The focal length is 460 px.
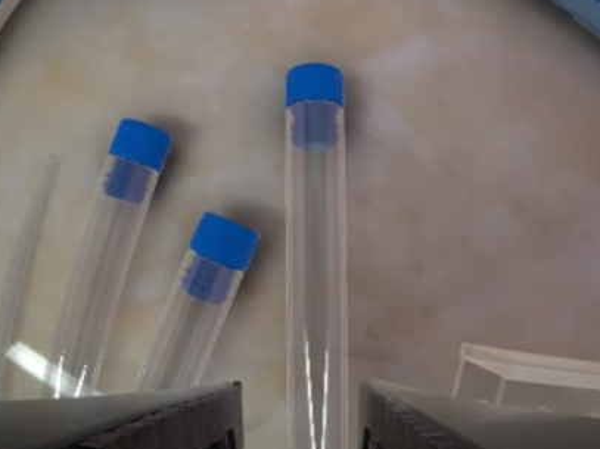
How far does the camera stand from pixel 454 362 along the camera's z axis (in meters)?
0.116

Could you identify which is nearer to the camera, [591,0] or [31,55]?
[591,0]

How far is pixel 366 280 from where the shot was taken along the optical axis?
12.0 centimetres

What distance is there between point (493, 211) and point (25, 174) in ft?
0.468

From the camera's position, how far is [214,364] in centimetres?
11.9

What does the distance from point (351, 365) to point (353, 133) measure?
0.064 m

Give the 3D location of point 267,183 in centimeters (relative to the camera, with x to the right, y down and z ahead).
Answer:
(-0.9, -1.1, 12.5)

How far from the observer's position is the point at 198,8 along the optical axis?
0.133 metres

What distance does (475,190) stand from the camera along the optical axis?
0.122 metres

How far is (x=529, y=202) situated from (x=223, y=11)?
11.0 centimetres

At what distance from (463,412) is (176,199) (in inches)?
4.04

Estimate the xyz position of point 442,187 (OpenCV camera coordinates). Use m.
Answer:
(0.040, -0.010, 0.123)

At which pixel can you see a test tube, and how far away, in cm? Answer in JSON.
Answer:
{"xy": [308, 274], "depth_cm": 10.6}

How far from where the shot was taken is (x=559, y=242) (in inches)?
4.68

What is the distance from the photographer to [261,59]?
13.0cm

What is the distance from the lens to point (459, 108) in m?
0.125
